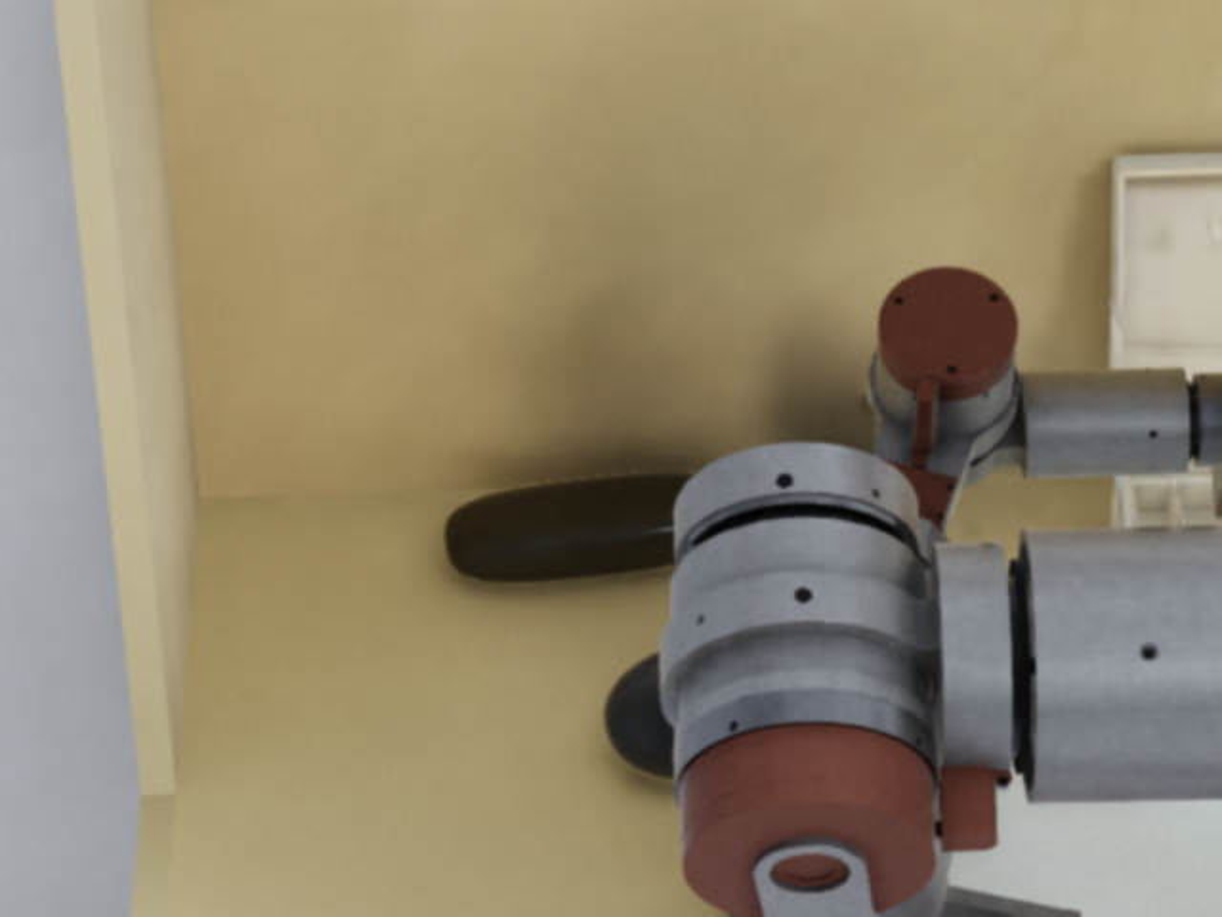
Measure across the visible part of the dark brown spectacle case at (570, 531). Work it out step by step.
Physical span ≈ 5.7 cm
Endpoints: (565, 479), (576, 578)
Apparent span = √((576 - 565)² + (578 - 479)²) = 100 px
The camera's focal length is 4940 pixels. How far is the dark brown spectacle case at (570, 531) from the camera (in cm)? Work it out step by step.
Distance from the camera = focal length × physical span / apparent span = 4940 × 5.7 / 100 = 281.6 cm
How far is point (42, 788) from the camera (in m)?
2.907
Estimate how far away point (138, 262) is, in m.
2.416
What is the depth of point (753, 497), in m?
1.837
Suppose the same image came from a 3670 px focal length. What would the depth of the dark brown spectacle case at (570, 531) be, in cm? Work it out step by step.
Distance from the camera = focal length × physical span / apparent span = 3670 × 5.7 / 100 = 209.2 cm
